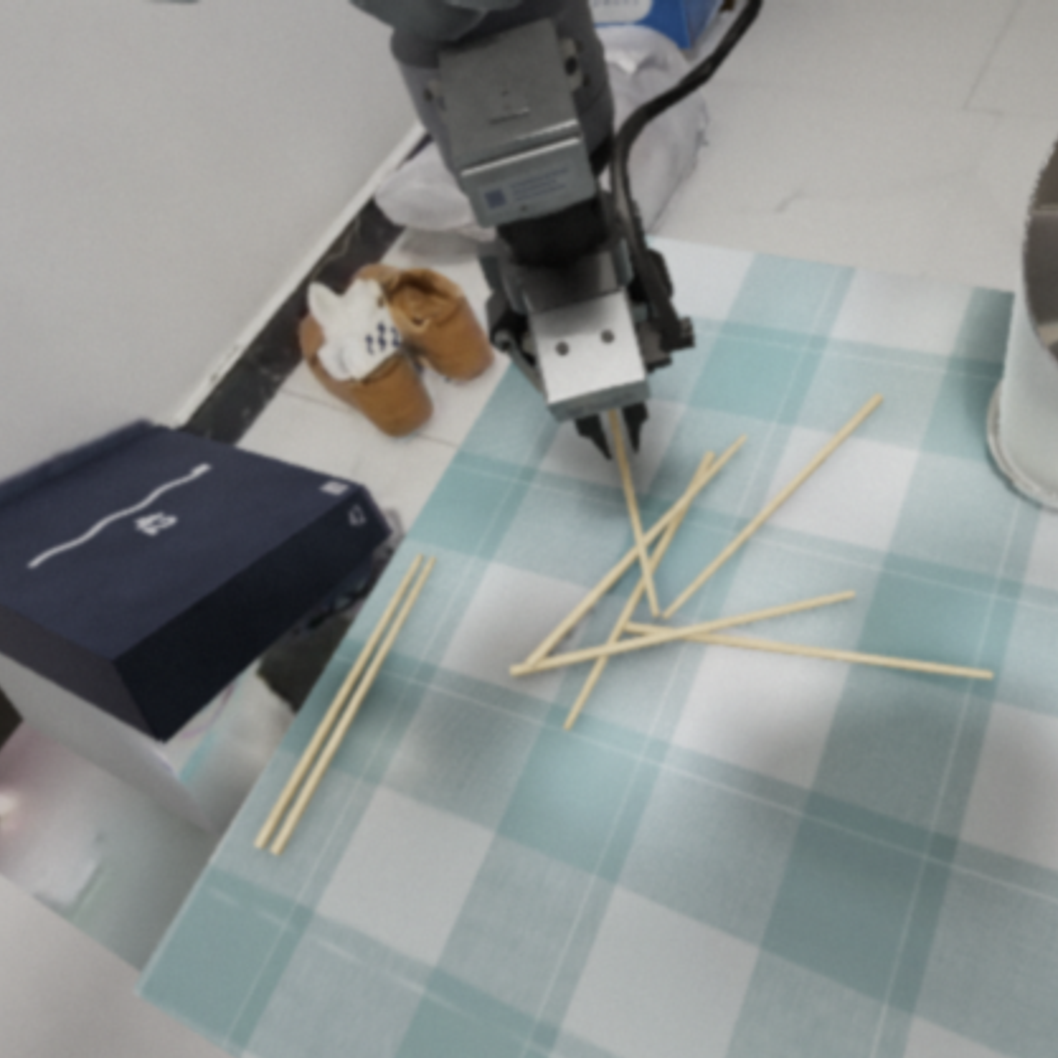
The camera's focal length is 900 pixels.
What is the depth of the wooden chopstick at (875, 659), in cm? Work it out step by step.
Physical size ~ 15.8 cm
Opposite edges: (692, 636), (991, 675)
Apparent size = sqrt((991 - 692)**2 + (675 - 636)**2) = 302 px
Depth = focal length * physical size / apparent size = 900 * 15.8 / 302 = 47.1 cm
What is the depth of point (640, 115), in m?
0.357
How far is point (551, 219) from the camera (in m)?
0.377
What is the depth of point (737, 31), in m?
0.359
